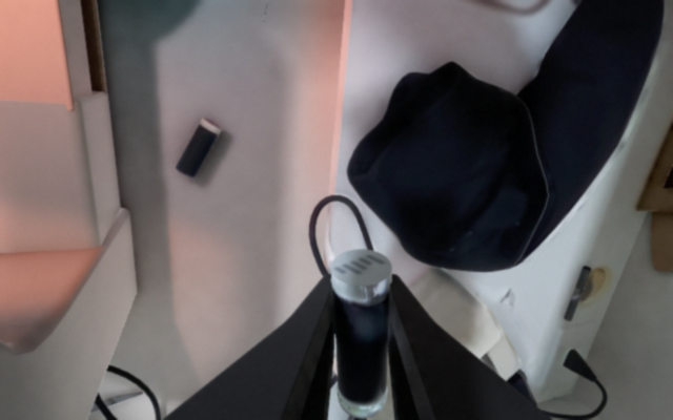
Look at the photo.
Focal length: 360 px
The segment joining the dark grey bar at (570, 312) and the black cord at (322, 271) has a length of 15.6 in.
The range from the camera to the point at (19, 370) is 6.3 in.
The camera is separated from the black thread spool at (351, 302) by 4.0 in.
The dark grey bar at (570, 312) is at a depth of 19.9 in.
Going straight from the point at (623, 110) to the black thread spool at (351, 302) covers 14.5 in.
In camera coordinates, the point at (60, 92) has a depth of 8.9 in.
Comparing the point at (623, 110) and the point at (104, 196), the smaller distance from the camera belongs to the point at (104, 196).
Judging by eye, the black cord at (322, 271) is 12.6 in from the camera.
